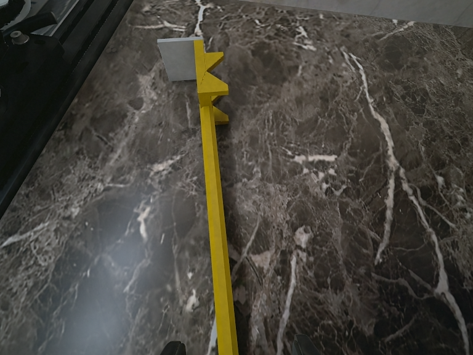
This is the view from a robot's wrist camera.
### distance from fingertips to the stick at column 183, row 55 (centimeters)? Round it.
Around 22 centimeters, I'd say.

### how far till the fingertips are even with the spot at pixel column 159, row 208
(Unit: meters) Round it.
0.11 meters more.

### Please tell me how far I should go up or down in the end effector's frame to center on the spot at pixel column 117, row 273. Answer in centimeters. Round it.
Move 3 centimeters down.

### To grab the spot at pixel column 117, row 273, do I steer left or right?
From what I can see, left.

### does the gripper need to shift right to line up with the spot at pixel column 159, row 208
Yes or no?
no

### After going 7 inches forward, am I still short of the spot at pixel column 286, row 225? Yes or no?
no

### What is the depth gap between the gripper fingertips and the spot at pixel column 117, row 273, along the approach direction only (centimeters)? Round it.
It's 8 centimeters.

